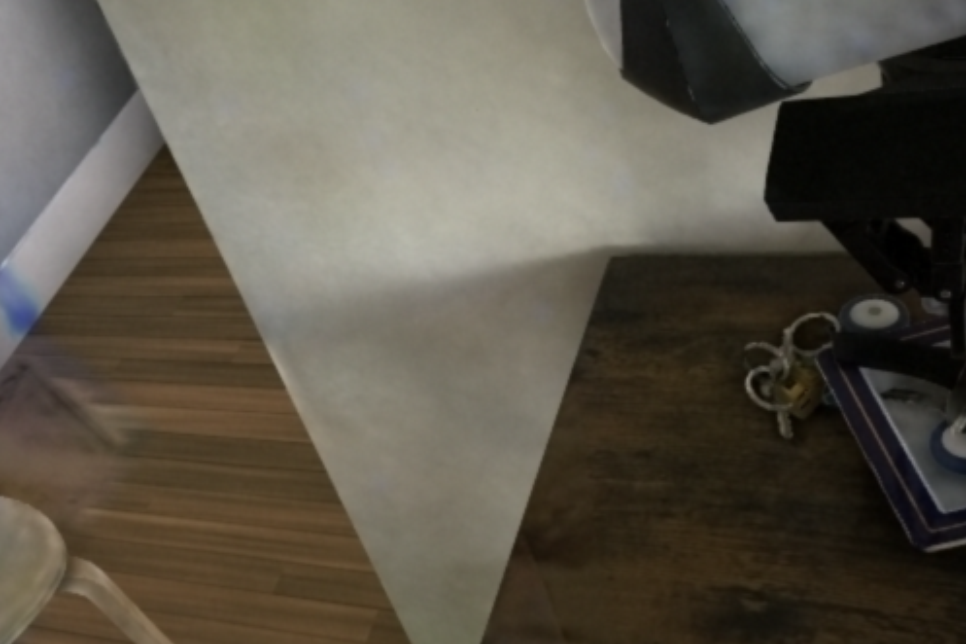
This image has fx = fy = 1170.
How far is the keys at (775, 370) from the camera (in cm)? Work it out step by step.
True size ≈ 5.0 cm
Endpoints: (753, 342), (810, 413)
Size in the image = √((810 - 753)² + (413 - 342)²) = 91 px
Distance from the camera = focal length × true size / size in the image = 1170 × 5.0 / 91 = 64.3 cm
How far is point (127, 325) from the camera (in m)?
2.247
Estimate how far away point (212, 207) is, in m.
0.907
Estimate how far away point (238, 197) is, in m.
0.889
